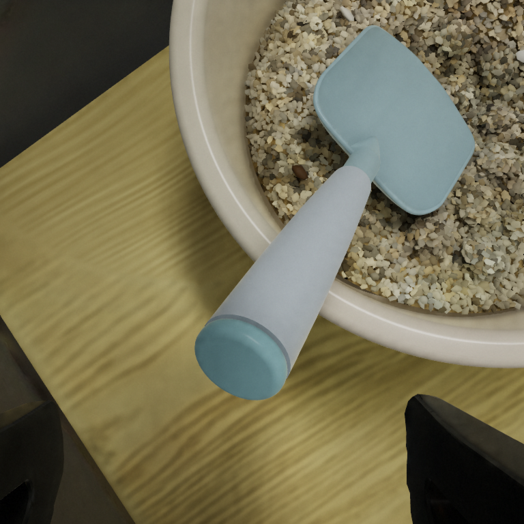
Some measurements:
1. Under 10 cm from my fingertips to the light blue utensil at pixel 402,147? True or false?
false
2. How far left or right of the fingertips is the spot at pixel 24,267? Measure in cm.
Around 15.2 cm to the left.
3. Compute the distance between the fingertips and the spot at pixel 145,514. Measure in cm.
I estimate 30.2 cm.
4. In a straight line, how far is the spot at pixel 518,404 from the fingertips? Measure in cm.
I'd put it at 30.3 cm.
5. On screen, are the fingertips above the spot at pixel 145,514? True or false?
True.
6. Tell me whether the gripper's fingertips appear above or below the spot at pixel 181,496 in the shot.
The gripper's fingertips appear above the spot at pixel 181,496 in the shot.
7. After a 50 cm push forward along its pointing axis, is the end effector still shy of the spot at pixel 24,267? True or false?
false
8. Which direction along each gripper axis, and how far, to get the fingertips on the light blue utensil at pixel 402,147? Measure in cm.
The gripper should go 6.7 cm to the right, 2.0 cm up and 17.1 cm forward.
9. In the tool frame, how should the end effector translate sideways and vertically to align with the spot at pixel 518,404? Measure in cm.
Aligning the claw with the spot at pixel 518,404 in the gripper's own frame takes 16.1 cm to the right and 14.3 cm down.
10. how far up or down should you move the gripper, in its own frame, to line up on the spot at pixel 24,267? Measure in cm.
The up/down offset of the spot at pixel 24,267 from the tool axis, in the gripper's own frame, is 7.7 cm down.
